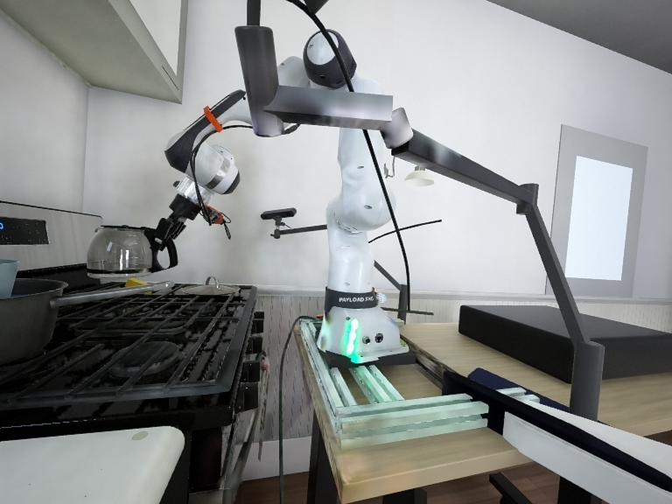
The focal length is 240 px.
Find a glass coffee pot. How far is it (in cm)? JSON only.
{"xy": [135, 254], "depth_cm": 65.7}
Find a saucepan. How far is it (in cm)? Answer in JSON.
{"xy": [31, 317], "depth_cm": 35.5}
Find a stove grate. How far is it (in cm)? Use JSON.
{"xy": [226, 377], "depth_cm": 35.7}
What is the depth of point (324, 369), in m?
0.496
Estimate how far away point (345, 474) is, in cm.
30.9
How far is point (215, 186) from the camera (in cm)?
65.7
